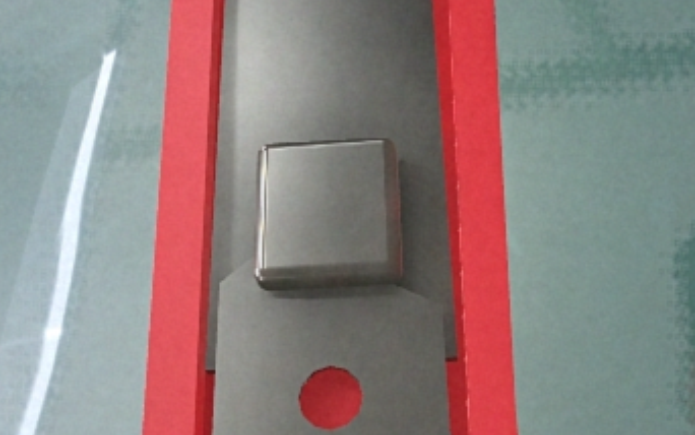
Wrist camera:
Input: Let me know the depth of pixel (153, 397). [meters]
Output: Roughly 0.080 metres.
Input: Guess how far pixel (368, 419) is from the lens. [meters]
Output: I'd estimate 0.079 metres.
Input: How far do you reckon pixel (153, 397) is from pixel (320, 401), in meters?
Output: About 0.013 metres apart.
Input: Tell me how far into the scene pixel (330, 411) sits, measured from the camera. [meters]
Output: Estimated at 0.082 metres.
